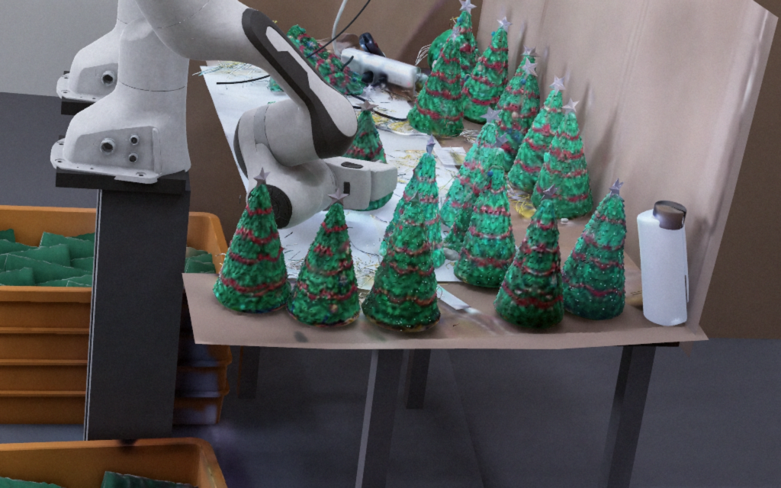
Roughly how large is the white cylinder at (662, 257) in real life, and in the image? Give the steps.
True size ~ 18.4 cm
Edge pixels: (661, 200), (664, 325)
Size in pixels = sqrt((664 - 661)**2 + (325 - 200)**2) = 125 px
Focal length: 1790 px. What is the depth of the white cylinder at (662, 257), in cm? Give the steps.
Depth = focal length * true size / size in pixels = 1790 * 18.4 / 125 = 263.5 cm
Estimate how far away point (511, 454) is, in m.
3.72
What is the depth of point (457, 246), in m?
2.73
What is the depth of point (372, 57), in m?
3.44
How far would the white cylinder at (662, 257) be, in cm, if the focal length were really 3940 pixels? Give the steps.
Depth = focal length * true size / size in pixels = 3940 * 18.4 / 125 = 580.0 cm
